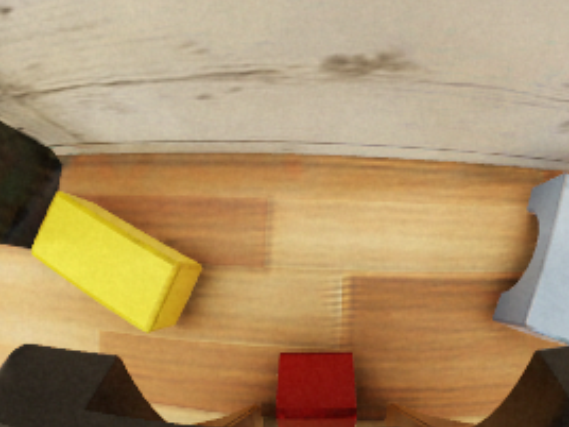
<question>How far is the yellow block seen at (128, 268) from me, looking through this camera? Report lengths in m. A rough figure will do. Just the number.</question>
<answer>0.14</answer>
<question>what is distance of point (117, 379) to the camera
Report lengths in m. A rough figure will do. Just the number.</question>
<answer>0.05</answer>
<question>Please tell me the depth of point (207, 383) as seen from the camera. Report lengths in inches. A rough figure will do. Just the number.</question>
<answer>6</answer>
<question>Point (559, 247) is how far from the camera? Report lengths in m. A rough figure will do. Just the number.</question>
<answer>0.13</answer>
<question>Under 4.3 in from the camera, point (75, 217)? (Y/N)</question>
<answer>N</answer>
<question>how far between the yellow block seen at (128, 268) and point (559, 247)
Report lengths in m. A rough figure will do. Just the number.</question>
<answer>0.15</answer>
